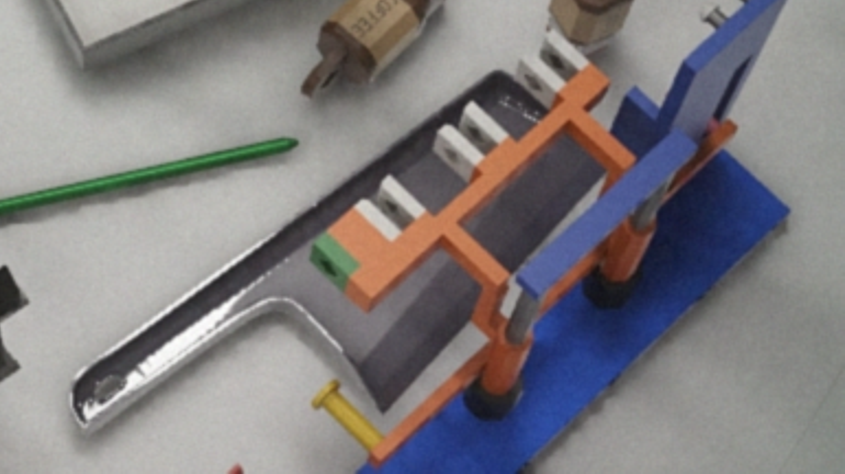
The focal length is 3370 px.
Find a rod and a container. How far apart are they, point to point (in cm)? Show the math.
Rod: at (115, 181), depth ≈ 196.8 cm
Container: at (361, 60), depth ≈ 198.1 cm
Difference across the image ≈ 16.1 cm
Depth difference = 198.1 − 196.8 = 1.3 cm
Total distance = √(difference across the image² + depth difference²) = √(16.1² + 1.3²) = 16.2 cm
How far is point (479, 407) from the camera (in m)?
1.904
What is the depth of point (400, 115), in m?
2.009
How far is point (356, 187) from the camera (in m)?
1.975
